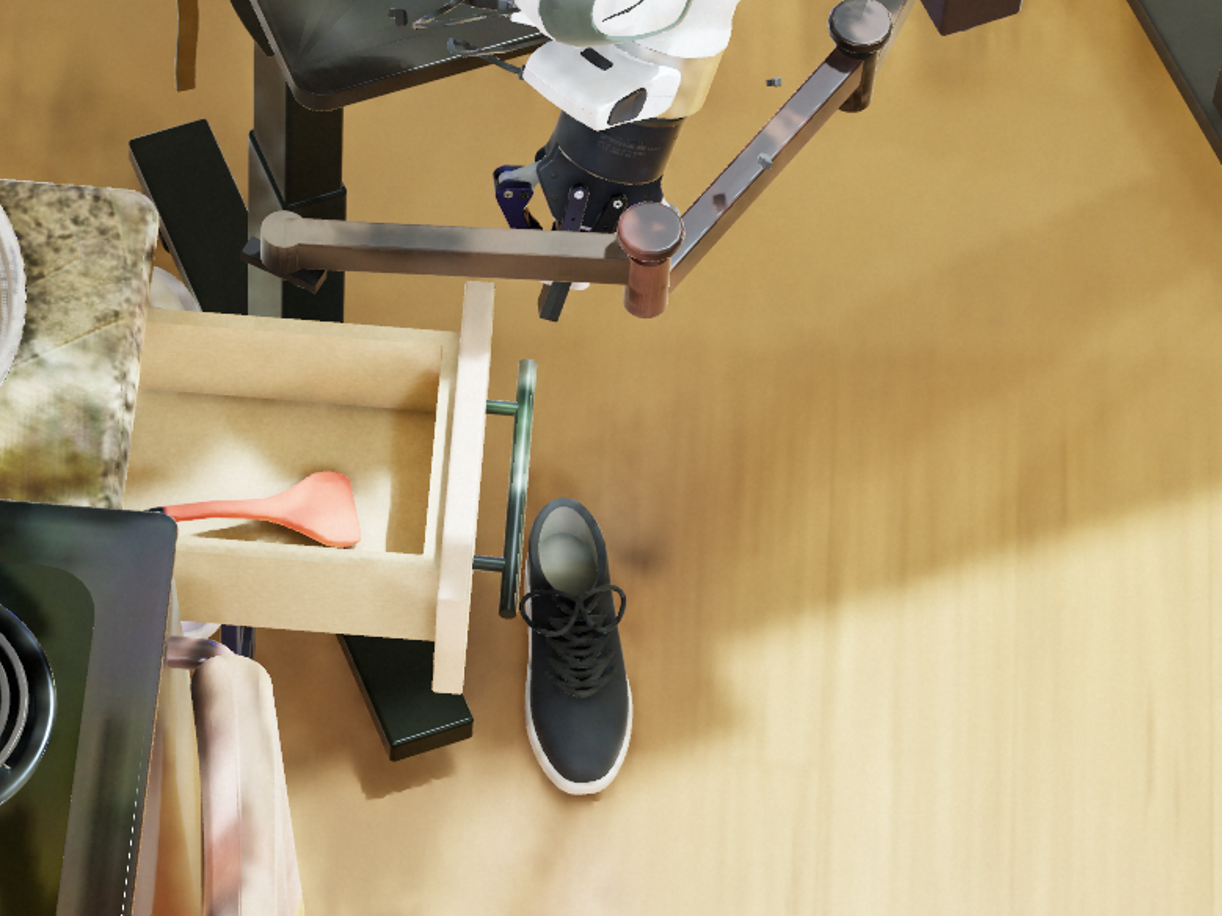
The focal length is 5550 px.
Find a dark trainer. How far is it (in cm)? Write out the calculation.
Position in the image: (590, 747)
Endpoints: (566, 497), (583, 793)
Apparent span = sqrt((583 - 566)**2 + (793 - 497)**2) = 296 px
Real span ~ 24.3 cm
Distance = focal length * real span / apparent span = 5550 * 24.3 / 296 = 455.6 cm
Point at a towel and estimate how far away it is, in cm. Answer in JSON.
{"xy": [236, 684], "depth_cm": 330.3}
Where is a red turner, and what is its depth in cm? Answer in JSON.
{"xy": [325, 510], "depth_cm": 352.5}
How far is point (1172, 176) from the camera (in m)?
4.640
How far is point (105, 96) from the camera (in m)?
4.658
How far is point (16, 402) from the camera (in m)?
3.435
